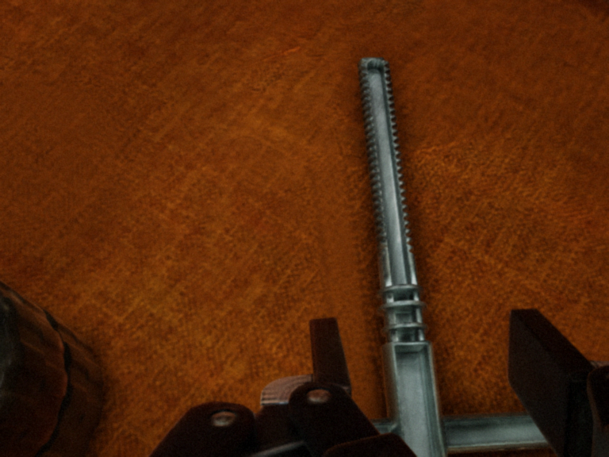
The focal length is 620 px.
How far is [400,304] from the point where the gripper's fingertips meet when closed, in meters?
0.028

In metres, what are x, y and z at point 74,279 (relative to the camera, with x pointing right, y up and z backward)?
(-0.080, -0.018, -0.215)

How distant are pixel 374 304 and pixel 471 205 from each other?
0.052 meters

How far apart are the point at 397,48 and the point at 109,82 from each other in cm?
11.8

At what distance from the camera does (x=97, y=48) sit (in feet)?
0.834

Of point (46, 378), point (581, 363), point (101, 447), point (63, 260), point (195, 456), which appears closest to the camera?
point (195, 456)

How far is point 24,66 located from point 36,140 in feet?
0.116

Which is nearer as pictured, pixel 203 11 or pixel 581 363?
pixel 581 363

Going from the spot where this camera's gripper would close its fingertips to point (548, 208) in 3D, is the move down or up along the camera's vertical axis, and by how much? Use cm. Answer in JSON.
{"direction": "up", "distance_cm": 3.9}

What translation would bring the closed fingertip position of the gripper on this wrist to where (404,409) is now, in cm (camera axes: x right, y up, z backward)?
(0.1, -2.5, -2.7)

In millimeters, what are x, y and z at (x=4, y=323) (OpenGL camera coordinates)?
(-70, -22, -145)

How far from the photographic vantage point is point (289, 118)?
0.793 ft

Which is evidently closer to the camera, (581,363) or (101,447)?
(581,363)

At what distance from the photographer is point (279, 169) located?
232mm

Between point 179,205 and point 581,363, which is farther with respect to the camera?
point 179,205

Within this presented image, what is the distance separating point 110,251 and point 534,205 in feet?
0.504

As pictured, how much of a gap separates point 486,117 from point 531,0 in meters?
0.071

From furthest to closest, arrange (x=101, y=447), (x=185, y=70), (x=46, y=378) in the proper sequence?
1. (x=185, y=70)
2. (x=101, y=447)
3. (x=46, y=378)

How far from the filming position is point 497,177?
0.232m

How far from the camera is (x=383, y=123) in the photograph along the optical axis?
0.759 feet

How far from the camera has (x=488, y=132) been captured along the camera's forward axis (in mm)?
240

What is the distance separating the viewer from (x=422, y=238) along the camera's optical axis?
222 millimetres

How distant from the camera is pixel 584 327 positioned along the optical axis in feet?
0.684

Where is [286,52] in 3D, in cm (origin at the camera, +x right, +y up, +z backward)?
(-0.7, 7.2, -25.5)

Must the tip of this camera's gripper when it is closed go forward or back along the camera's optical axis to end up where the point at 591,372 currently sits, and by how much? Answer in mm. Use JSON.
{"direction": "back", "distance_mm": 44}

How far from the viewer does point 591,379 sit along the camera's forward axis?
12.0 centimetres

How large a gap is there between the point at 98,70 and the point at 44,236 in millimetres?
73
